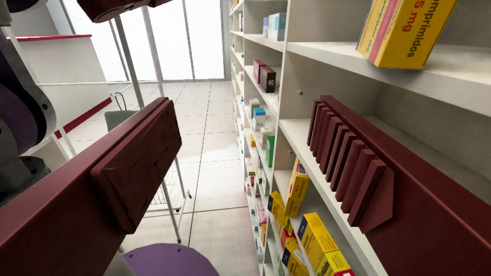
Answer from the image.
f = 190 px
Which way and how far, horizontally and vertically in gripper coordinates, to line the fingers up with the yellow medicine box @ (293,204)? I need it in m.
0.087 m right; 0.238 m down

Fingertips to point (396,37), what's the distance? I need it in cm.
approximately 10.1 cm

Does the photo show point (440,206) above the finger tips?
no

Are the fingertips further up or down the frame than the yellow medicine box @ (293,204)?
up

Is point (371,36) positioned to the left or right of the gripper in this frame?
right

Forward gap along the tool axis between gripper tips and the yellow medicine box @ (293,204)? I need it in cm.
approximately 15.7 cm

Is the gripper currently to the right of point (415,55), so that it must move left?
no

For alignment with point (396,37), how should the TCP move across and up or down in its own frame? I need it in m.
0.084 m right; 0.030 m up

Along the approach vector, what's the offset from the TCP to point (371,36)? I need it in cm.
approximately 9.6 cm

